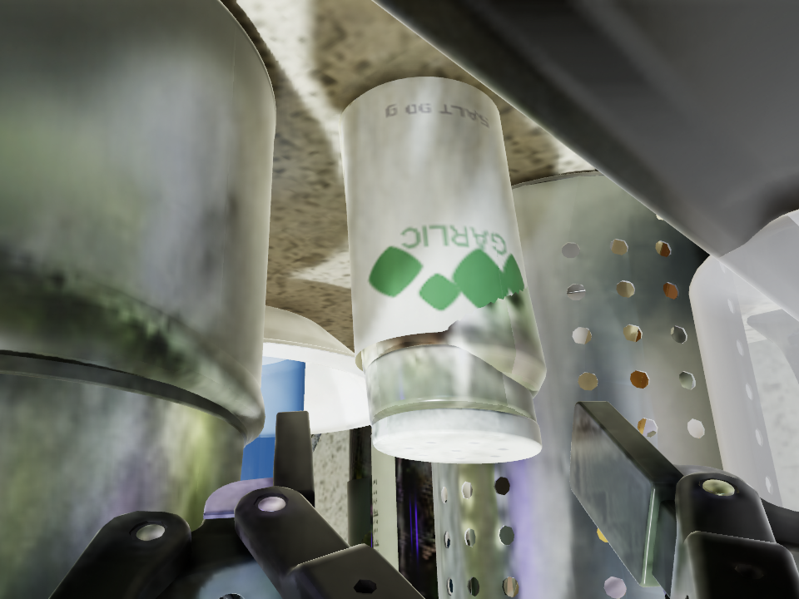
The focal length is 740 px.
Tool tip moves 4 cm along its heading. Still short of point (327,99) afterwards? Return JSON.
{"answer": true}
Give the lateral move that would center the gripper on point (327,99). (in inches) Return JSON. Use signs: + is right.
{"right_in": -0.9}
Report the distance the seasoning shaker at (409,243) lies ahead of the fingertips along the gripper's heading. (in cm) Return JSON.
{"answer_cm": 2.4}
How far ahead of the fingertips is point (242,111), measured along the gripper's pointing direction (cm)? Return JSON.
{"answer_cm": 3.3}
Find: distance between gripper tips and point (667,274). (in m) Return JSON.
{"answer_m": 0.120}
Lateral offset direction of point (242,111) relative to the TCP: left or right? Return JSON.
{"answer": "left"}
